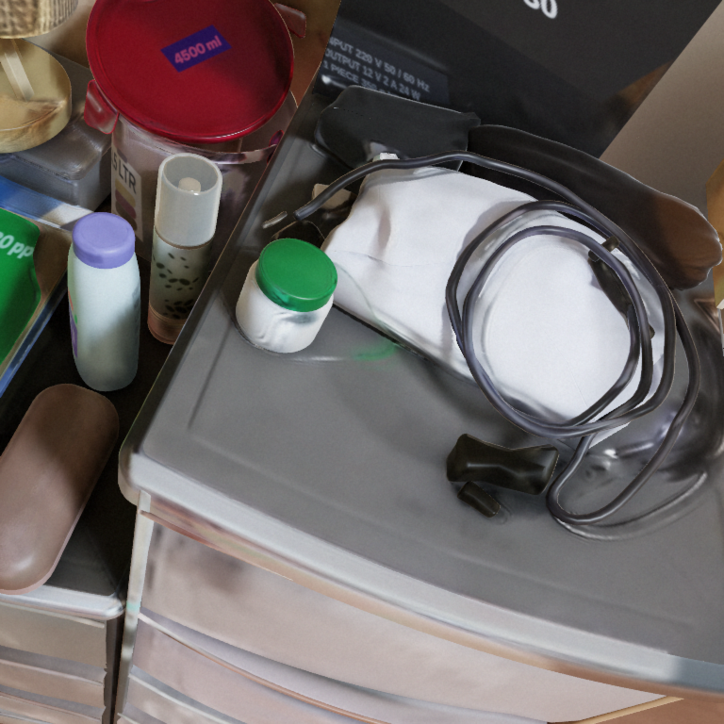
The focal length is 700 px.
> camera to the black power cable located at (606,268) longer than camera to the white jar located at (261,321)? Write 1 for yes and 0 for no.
1
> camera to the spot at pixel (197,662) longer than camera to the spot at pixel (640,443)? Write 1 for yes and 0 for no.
1
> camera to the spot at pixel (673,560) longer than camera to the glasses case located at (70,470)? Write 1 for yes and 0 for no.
0
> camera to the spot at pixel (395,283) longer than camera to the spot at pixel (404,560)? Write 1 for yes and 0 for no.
1
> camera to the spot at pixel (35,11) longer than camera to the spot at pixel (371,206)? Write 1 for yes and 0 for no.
1
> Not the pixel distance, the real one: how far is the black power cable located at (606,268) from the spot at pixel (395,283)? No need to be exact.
The distance is about 15 centimeters.
